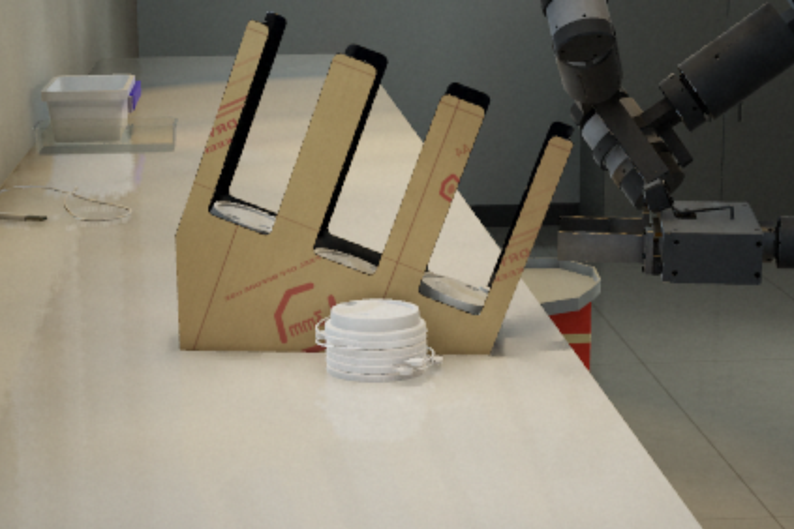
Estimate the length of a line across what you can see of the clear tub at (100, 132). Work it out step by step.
Physical size ≈ 22.6 cm
Edges: (35, 137), (176, 134)
Apparent size = √((176 − 35)² + (137 − 134)²) = 141 px
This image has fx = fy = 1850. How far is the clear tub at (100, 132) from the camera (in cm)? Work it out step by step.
Depth = focal length × physical size ÷ apparent size = 1850 × 22.6 ÷ 141 = 296.5 cm
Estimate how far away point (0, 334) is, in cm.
179.6
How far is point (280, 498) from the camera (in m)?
1.31
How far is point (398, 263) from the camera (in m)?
1.68
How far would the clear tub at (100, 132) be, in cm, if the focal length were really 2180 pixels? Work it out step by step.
Depth = focal length × physical size ÷ apparent size = 2180 × 22.6 ÷ 141 = 349.4 cm
